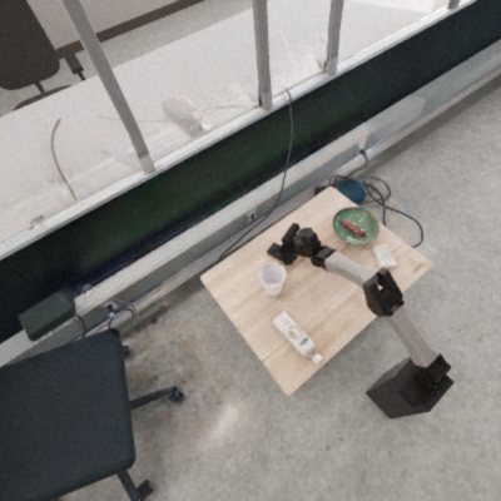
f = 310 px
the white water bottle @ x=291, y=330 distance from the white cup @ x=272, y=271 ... 0.243 metres.
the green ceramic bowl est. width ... 0.197 metres.
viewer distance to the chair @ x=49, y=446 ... 1.030 metres.
